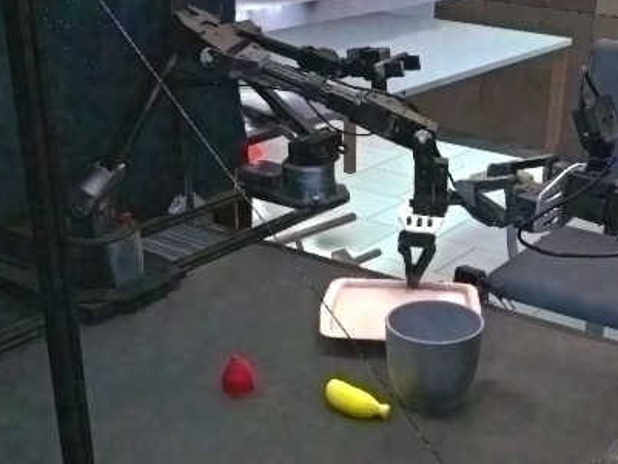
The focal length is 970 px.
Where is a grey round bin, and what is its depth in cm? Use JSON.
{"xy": [438, 346], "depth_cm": 114.9}
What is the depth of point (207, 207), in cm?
182.1
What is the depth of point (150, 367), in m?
1.283
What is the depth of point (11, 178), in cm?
158.4
